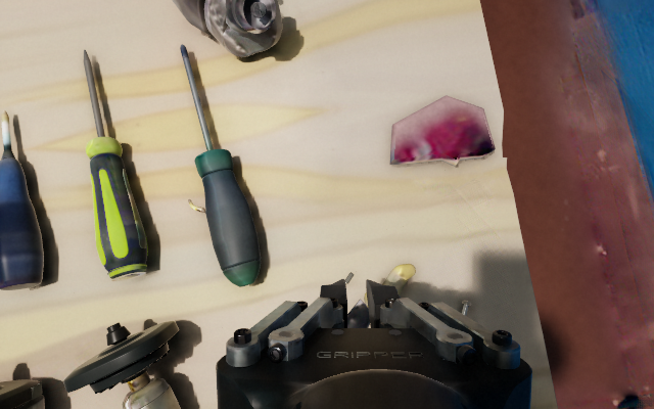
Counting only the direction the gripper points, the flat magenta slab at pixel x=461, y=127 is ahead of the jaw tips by 114 mm.
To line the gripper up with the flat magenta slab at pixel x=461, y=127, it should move 95 mm to the right and 102 mm up.
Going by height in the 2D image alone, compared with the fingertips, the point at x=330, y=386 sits lower.
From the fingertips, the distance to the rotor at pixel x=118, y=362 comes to 167 mm.
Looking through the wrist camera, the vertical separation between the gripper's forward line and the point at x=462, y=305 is 45 mm down.
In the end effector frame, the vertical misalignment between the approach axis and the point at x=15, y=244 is 7 mm up.
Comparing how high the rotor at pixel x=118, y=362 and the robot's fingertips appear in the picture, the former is lower.
